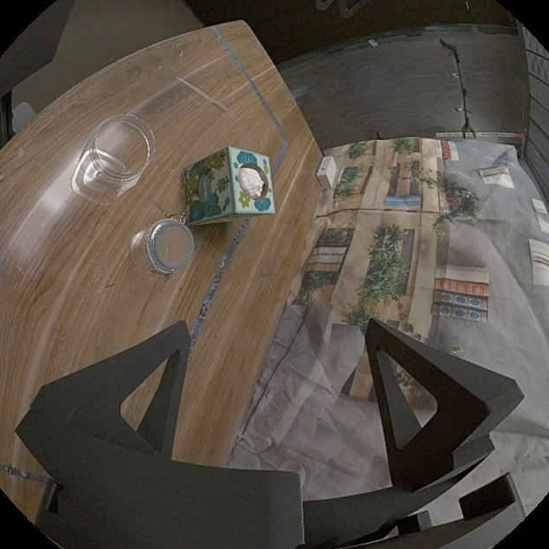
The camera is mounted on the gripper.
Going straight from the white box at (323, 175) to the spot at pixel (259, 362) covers 707 mm.
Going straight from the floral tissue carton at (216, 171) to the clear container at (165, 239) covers 142 mm.
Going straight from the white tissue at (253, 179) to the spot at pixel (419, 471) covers 397 mm.
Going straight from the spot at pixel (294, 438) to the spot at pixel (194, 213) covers 537 mm.
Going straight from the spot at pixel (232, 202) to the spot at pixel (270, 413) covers 507 mm.
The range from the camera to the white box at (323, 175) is 868 mm.
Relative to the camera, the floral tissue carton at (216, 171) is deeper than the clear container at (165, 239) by 54 mm.
